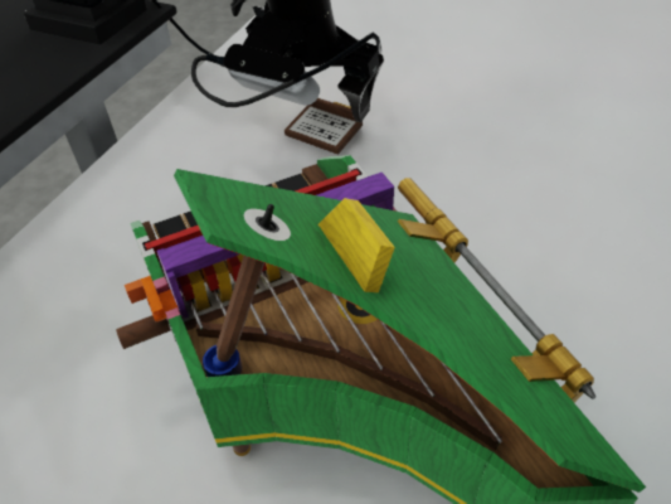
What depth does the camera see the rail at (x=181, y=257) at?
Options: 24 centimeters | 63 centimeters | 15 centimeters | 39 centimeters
39 centimeters
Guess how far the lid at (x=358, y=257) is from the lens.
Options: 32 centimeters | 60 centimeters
32 centimeters
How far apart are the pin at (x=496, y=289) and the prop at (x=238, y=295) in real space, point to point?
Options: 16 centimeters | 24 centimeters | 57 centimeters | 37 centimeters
16 centimeters
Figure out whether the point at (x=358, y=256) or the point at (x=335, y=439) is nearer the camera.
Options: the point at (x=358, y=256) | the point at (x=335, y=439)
the point at (x=358, y=256)
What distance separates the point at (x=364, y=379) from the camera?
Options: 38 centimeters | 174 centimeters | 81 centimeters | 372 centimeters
38 centimeters
